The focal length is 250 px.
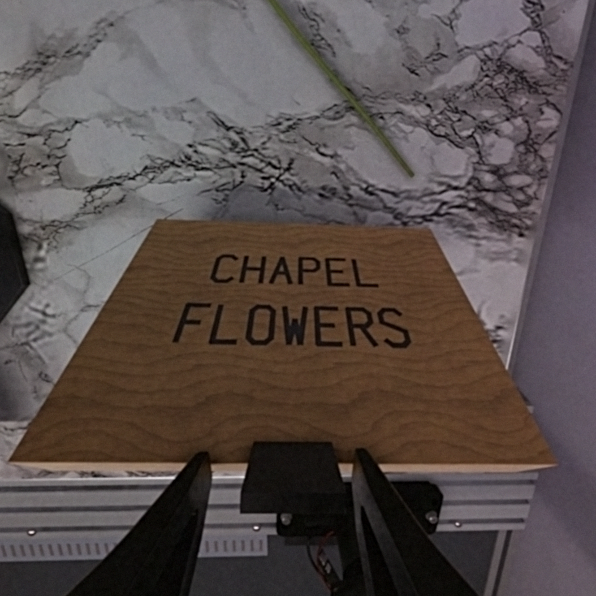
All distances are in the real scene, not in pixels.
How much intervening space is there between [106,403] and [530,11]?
387mm

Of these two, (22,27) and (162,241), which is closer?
(162,241)

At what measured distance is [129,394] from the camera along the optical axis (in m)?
0.10

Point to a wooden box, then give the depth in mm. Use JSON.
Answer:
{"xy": [206, 312], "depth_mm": 132}

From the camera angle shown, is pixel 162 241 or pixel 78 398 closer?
pixel 78 398

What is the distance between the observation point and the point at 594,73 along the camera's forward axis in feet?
0.87

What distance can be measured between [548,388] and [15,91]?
23.55 inches

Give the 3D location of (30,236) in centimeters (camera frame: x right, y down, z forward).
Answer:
(-24.0, -5.5, 23.3)

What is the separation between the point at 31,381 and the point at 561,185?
61.7 centimetres

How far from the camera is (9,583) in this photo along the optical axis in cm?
32.3

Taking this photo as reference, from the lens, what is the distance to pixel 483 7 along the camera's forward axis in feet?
0.67

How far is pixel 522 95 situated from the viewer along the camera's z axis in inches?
8.57

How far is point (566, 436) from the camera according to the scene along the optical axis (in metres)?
0.28

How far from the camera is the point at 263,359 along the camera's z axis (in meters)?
0.12

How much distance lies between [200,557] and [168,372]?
1.250ft

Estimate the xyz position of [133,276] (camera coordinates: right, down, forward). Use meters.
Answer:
(-0.095, -0.012, 0.147)

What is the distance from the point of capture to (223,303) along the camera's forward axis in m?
0.14

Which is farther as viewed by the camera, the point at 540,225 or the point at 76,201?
the point at 540,225
